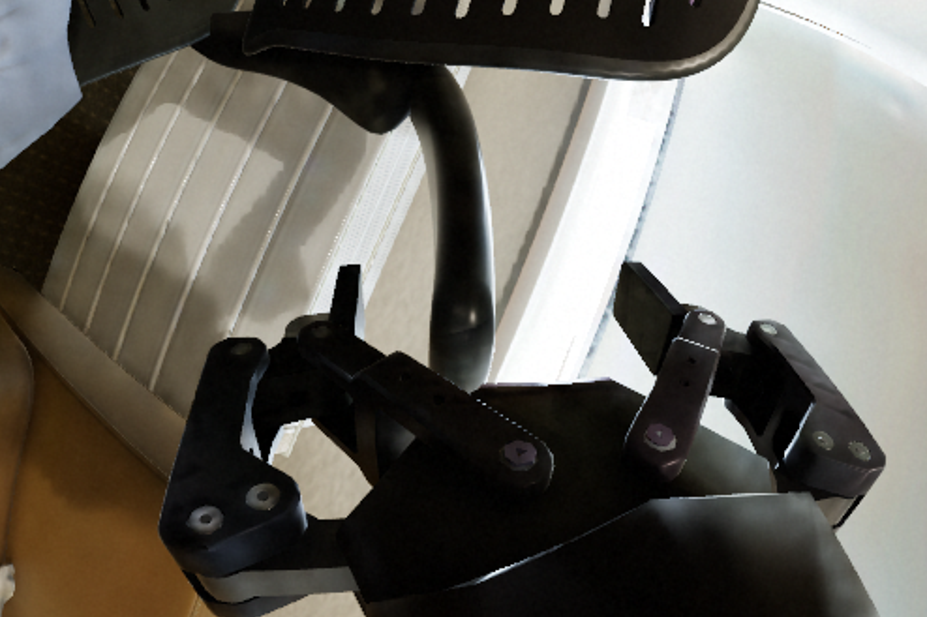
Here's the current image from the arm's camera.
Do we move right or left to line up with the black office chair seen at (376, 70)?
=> Left
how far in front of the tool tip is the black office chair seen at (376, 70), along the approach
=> 0.169 meters
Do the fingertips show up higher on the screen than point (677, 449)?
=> Yes
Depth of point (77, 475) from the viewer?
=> 0.339 meters
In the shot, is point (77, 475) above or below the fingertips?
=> Below
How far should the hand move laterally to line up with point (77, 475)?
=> Left by 0.299 meters
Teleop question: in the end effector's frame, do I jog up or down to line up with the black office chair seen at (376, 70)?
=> Up
